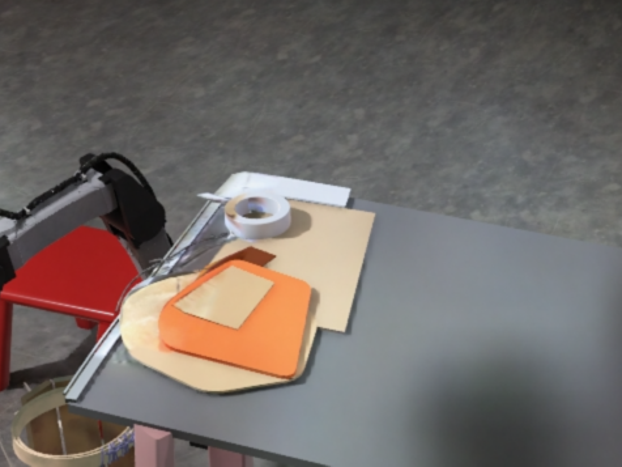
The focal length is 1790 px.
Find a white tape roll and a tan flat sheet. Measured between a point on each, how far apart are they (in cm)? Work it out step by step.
White tape roll: pixel (241, 206), depth ≈ 240.0 cm
Tan flat sheet: pixel (312, 233), depth ≈ 237.2 cm
Offset across the image ≈ 10.5 cm
Depth offset = 240.0 − 237.2 = 2.8 cm
Distance = √(offset across the image² + depth offset²) = √(10.5² + 2.8²) = 10.9 cm
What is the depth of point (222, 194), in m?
2.457
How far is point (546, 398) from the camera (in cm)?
205.1
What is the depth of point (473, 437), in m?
1.983
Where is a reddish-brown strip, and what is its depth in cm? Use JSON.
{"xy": [252, 254], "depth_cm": 231.5}
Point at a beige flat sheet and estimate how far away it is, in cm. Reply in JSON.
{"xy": [241, 285], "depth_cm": 222.7}
